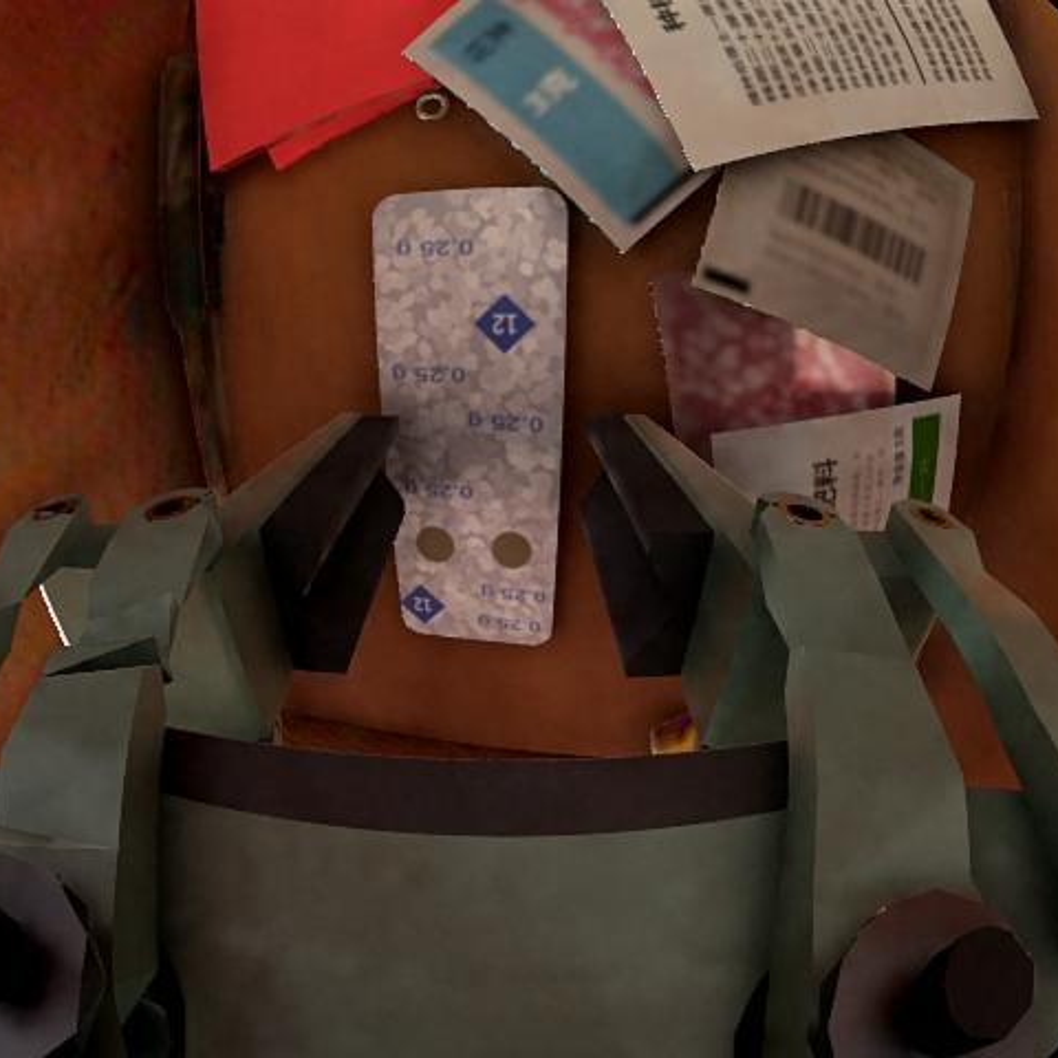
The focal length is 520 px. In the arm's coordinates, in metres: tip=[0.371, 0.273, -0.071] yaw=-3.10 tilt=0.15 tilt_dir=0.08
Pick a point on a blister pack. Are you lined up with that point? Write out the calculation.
Blister pack: at (466, 463)
Going straight down, the gripper lands at: (498, 454)
Offset right in the image ≈ -0.007 m
Offset up in the image ≈ -0.003 m
Image right, in the arm's axes = (cos(yaw), sin(yaw)) = (cos(-3.10), sin(-3.10)) = (-0.999, -0.042)
Image up, in the arm's axes = (-sin(yaw), cos(yaw)) = (0.042, -0.999)
Move = offset right · image right + offset up · image up = -0.007 · (-0.999, -0.042) + (-0.003) · (0.042, -0.999) = (0.007, 0.003) m
Goal = tip + move = (0.371, 0.273) + (0.007, 0.003) = (0.378, 0.276) m
Distance to move = √(0.007² + 0.003²) = 0.008 m
Lined up (within 0.02 m)? 0.008 < 0.02, so yes
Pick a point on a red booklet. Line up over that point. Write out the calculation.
Red booklet: at (300, 150)
Going straight down, the gripper lands at: (498, 454)
Offset right in the image ≈ -0.044 m
Offset up in the image ≈ 0.069 m
Image right, in the arm's axes = (cos(yaw), sin(yaw)) = (cos(-3.10), sin(-3.10)) = (-0.999, -0.042)
Image up, in the arm's axes = (-sin(yaw), cos(yaw)) = (0.042, -0.999)
Move = offset right · image right + offset up · image up = -0.044 · (-0.999, -0.042) + 0.069 · (0.042, -0.999) = (0.047, -0.067) m
Goal = tip + move = (0.371, 0.273) + (0.047, -0.067) = (0.418, 0.206) m
Distance to move = √(0.047² + (-0.067)²) = 0.082 m
Already lined up (within 0.02 m)? 0.082 ≥ 0.02, so no
